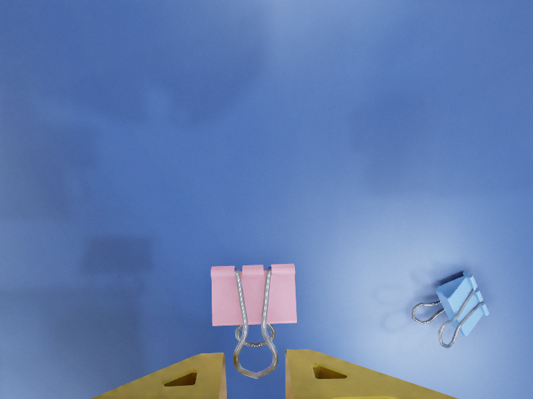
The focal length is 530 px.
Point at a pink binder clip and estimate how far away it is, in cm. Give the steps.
Location: (264, 306)
Opposite edges: (252, 265), (256, 378)
Size in pixels = sqrt((256 - 252)^2 + (378 - 265)^2) = 113 px
Real size ≈ 1.9 cm
Distance from the camera = focal length * real size / size in pixels = 530 * 1.9 / 113 = 8.9 cm
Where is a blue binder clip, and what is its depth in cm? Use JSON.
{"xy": [459, 306], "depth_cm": 13.7}
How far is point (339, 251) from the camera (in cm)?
13.5
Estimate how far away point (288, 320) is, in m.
0.09
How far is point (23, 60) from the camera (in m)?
0.11
